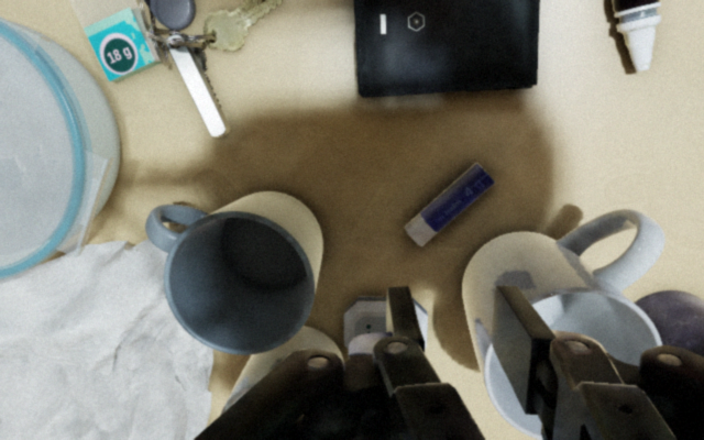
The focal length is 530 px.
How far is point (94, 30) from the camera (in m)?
0.34
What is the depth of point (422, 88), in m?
0.34
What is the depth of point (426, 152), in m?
0.37
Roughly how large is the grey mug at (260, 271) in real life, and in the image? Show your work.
Real size ≈ 9.2 cm
Opposite edges: (164, 285), (320, 264)
Size in pixels = √((320 - 164)² + (285 - 264)²) = 157 px
